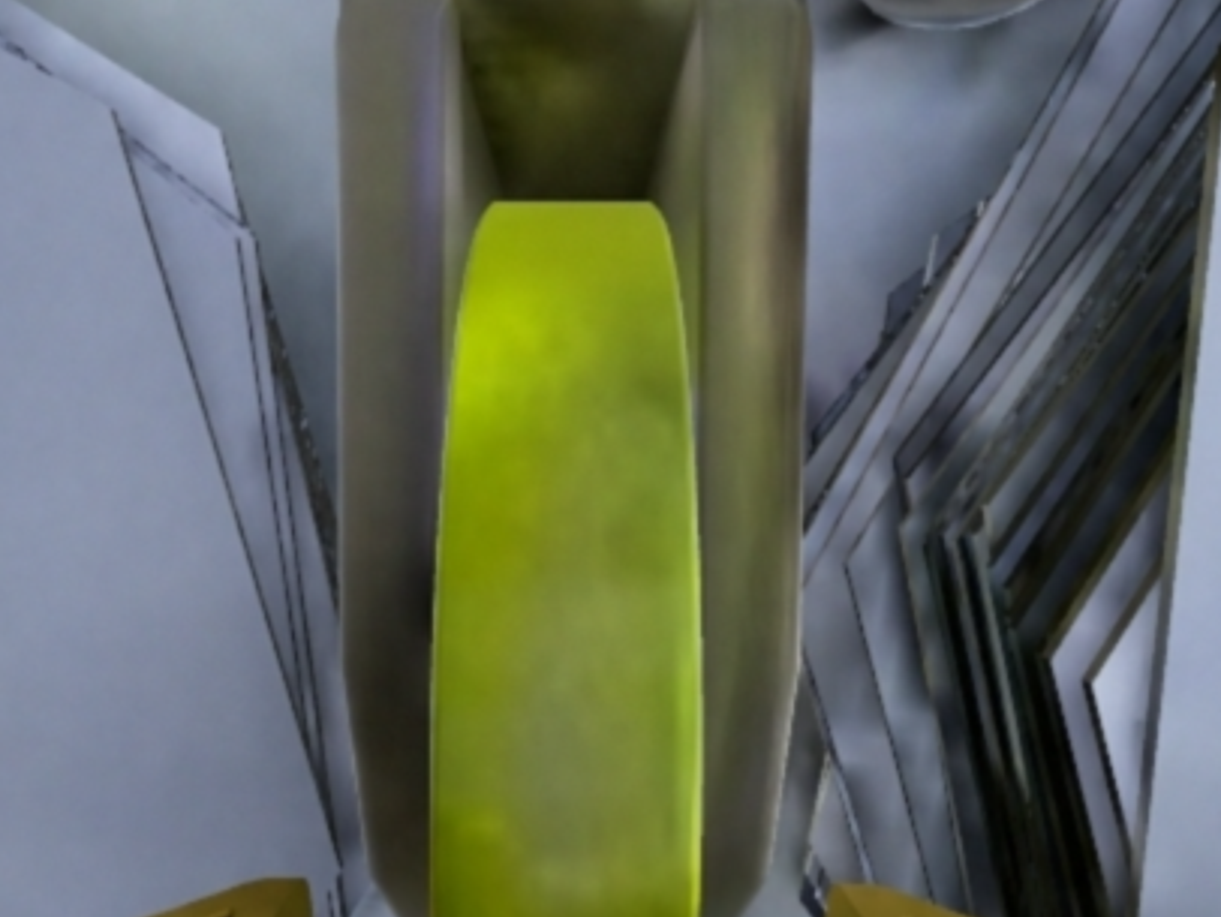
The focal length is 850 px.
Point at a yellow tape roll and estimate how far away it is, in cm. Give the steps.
Location: (590, 699)
Endpoints: (430, 685), (699, 685)
Apparent size = 699 − 430 = 269 px
Physical size ≈ 2.1 cm
Distance = focal length × physical size / apparent size = 850 × 2.1 / 269 = 6.6 cm
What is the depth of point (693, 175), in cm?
11.2
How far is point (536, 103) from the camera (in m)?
0.139
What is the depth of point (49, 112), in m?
0.157
